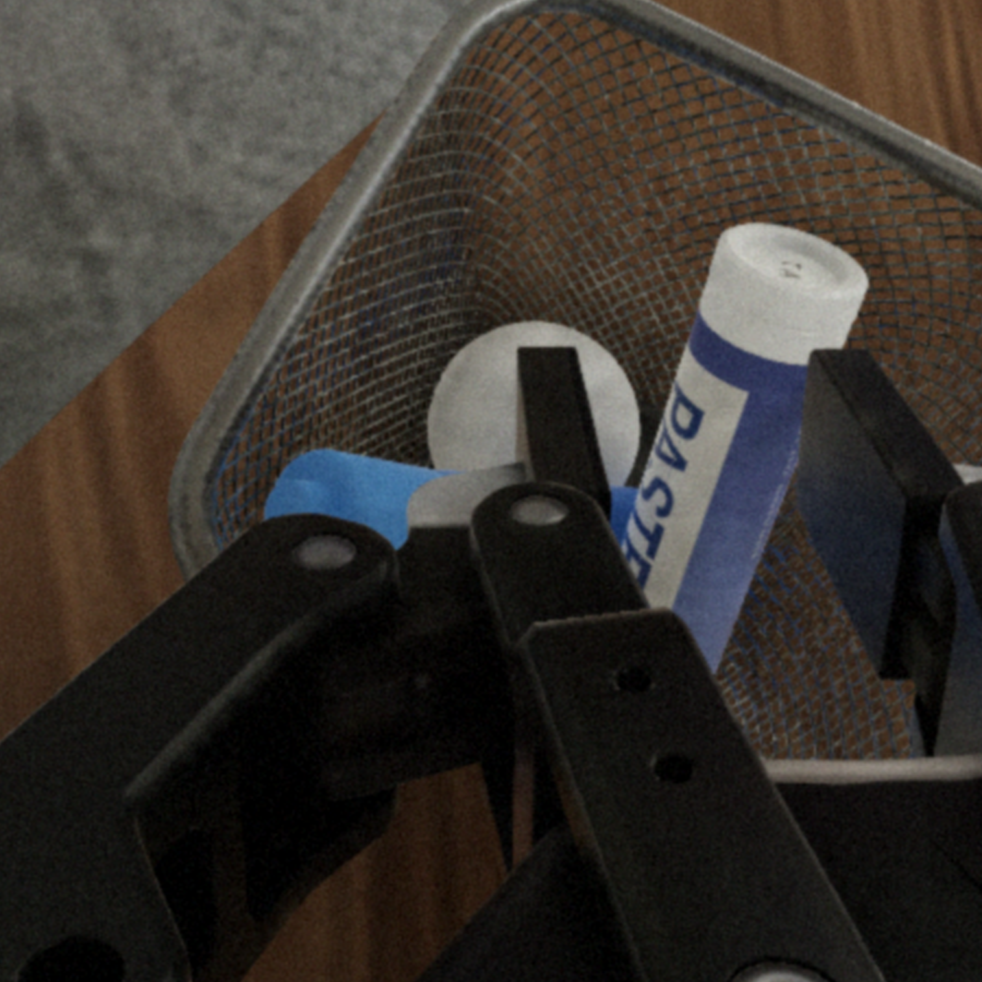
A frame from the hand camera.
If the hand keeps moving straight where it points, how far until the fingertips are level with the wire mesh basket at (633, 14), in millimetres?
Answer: 41 millimeters.
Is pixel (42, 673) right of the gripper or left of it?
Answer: Left.
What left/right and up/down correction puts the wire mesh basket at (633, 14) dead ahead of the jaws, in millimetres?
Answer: 2 millimeters left, 42 millimeters up.
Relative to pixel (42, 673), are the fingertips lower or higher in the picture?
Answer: Higher.
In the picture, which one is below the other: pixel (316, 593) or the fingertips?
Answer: Pixel (316, 593).
